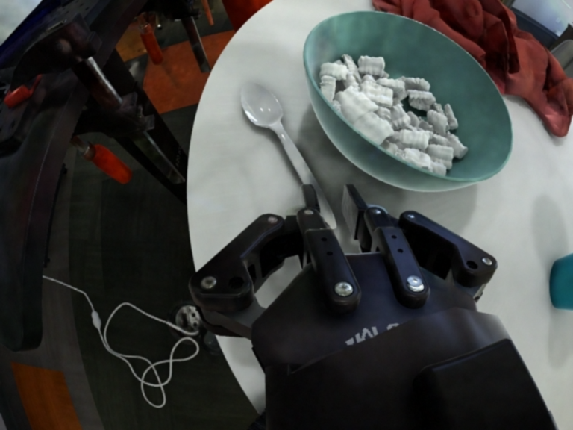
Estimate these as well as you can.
Input: At what distance from the camera does the white spoon at pixel (259,108) appear, in mm? Leave out the unit.
Output: 204
Input: Range to point (456,225), in mm? Leave out the unit.
Output: 181
Input: Can you measure point (279,292) to the white spoon at pixel (259,108), in mm? Leave out the unit.
Output: 150
Input: Tell me the distance from the viewpoint to point (279,292). (Unit: mm) Leave out the unit.
Output: 166
Input: what depth is point (470,216) at
(Unit: mm) Leave out the unit.
Output: 184
